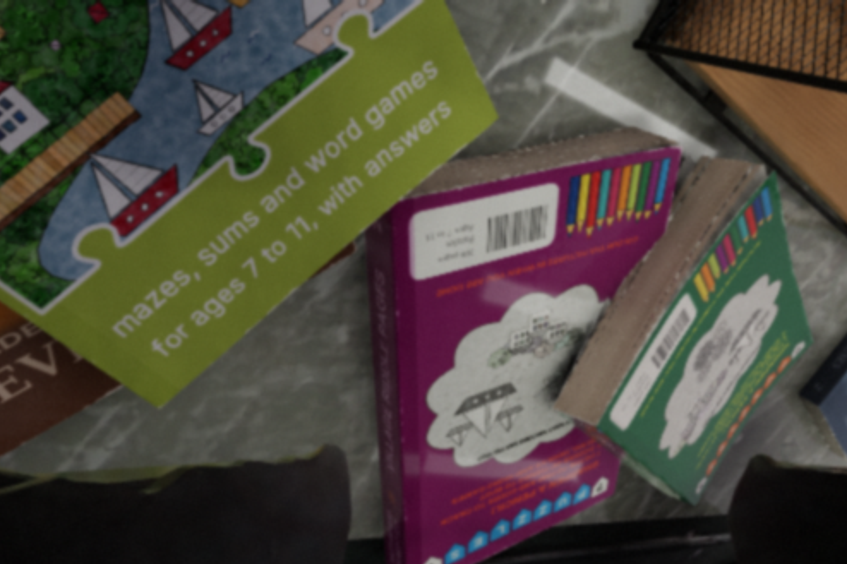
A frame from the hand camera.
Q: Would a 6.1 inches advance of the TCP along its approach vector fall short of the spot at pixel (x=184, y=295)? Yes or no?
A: No
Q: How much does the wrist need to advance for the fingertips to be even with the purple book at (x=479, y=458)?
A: About 6.2 inches
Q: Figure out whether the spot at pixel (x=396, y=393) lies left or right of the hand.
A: Left
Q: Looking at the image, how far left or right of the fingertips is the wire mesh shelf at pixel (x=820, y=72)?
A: Right by 6.3 inches
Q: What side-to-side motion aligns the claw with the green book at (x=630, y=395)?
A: Right by 2.4 inches
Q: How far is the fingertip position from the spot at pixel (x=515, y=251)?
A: About 6.7 inches
